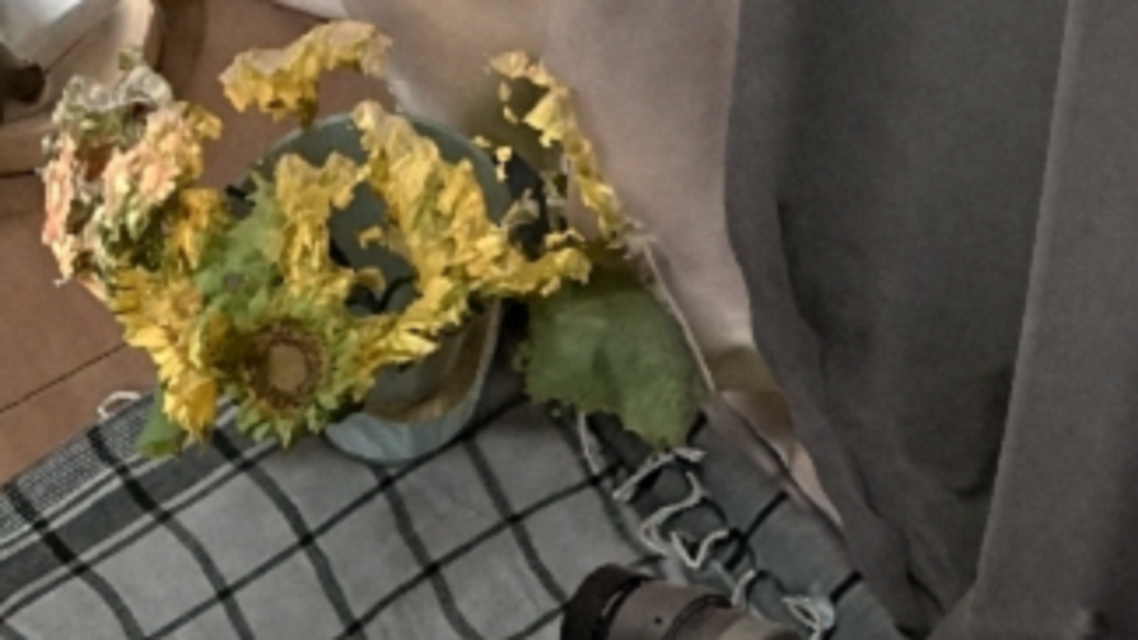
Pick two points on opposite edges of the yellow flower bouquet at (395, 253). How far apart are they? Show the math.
Physical span ~ 29.9 cm
Endpoints: (56, 253), (650, 253)
Span in the image = 650 - 56 = 594 px
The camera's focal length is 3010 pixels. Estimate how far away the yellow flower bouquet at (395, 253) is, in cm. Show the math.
Depth = focal length * physical span / span in the image = 3010 * 29.9 / 594 = 151.5 cm
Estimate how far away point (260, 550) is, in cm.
167.6
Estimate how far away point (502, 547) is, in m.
1.664
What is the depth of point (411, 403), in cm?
160.5
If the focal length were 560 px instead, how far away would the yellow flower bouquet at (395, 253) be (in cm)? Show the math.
Depth = focal length * physical span / span in the image = 560 * 29.9 / 594 = 28.2 cm
